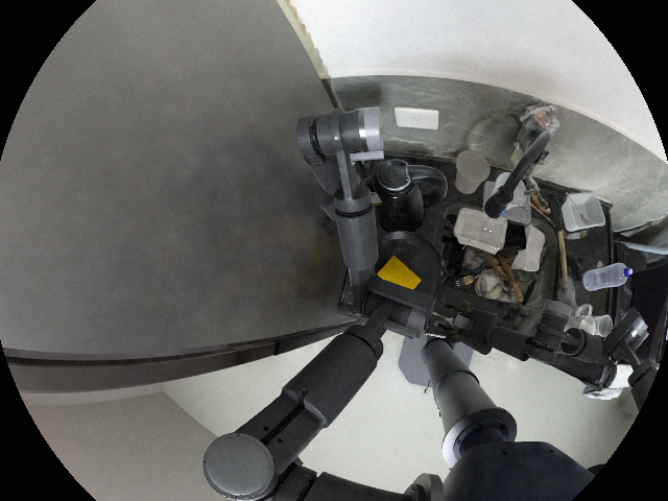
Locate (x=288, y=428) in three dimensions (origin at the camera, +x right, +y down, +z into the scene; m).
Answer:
(-0.055, 0.217, 0.230)

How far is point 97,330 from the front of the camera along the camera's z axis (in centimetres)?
12.7

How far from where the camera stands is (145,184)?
0.165m

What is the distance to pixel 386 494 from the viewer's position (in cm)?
17.5

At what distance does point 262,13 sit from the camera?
215mm

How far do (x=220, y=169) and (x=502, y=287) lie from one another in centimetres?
86.4

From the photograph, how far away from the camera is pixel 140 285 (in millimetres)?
174

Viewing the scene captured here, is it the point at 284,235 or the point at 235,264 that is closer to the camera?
the point at 235,264

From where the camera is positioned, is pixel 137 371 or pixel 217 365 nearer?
pixel 137 371

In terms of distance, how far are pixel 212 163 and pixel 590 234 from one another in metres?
1.086

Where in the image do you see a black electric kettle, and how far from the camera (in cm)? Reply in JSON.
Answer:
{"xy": [397, 199], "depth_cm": 54.6}

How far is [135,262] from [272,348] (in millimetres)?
314

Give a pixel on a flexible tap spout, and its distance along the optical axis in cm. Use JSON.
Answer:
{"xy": [499, 205], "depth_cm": 36.7}

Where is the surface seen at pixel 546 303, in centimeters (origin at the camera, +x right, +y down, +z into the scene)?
(36.3, 9.0, 28.6)

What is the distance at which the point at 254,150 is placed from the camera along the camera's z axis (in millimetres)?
297

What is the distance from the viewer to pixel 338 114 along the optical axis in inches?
9.61

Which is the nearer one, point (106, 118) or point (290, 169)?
point (106, 118)

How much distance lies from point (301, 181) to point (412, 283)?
0.402 meters

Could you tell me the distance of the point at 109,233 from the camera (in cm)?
13.8
